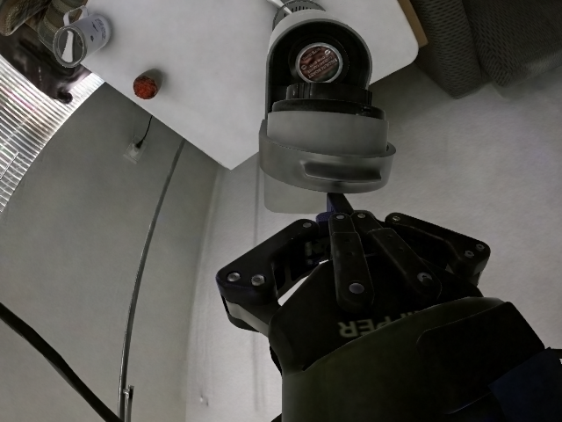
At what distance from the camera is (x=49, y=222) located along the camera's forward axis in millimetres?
504

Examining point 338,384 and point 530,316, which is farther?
point 530,316

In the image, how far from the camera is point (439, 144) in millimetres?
527

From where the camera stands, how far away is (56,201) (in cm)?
54.2

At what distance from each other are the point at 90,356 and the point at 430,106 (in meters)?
1.248

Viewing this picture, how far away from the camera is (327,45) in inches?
7.78

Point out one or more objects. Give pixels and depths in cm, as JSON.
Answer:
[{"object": "red-topped cup", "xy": [153, 76], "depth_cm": 40.6}, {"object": "grey coffee machine", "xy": [335, 140], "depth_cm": 14.6}, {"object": "white mug", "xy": [99, 26], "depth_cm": 29.1}]

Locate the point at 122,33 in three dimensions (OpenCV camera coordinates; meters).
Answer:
(-0.341, -0.380, 0.347)

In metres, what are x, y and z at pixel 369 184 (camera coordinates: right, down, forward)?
(0.059, -0.018, 0.156)

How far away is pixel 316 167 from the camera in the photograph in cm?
14.7

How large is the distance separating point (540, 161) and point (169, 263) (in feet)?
3.848

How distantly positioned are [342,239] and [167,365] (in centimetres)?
85.4

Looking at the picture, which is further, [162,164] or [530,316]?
[162,164]

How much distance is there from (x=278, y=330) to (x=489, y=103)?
780mm

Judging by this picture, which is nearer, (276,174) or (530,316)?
(276,174)

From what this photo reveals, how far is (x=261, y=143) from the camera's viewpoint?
0.578ft

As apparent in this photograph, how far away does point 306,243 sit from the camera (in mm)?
117

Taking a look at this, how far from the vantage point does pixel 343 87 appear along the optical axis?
149 millimetres
